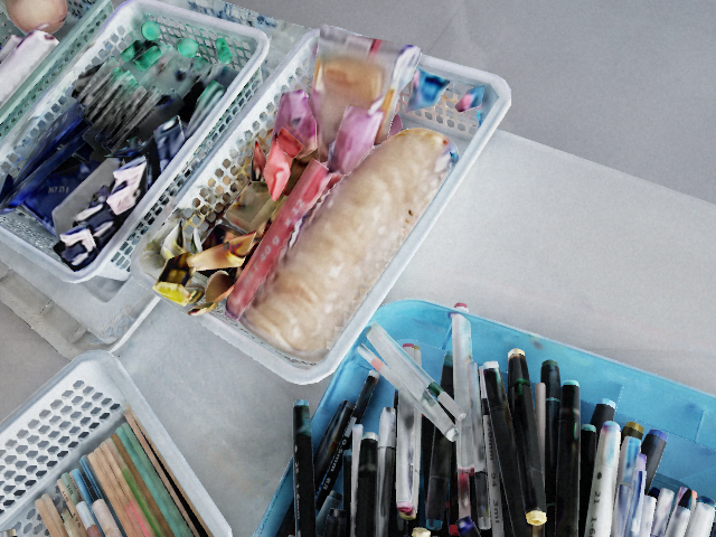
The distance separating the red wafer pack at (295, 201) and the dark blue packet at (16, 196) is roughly 335 mm.
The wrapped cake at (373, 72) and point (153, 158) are 242 mm apart.
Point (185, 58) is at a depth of 787 mm.
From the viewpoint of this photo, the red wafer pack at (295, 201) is 622 mm away.
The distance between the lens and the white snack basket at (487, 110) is 633 mm.
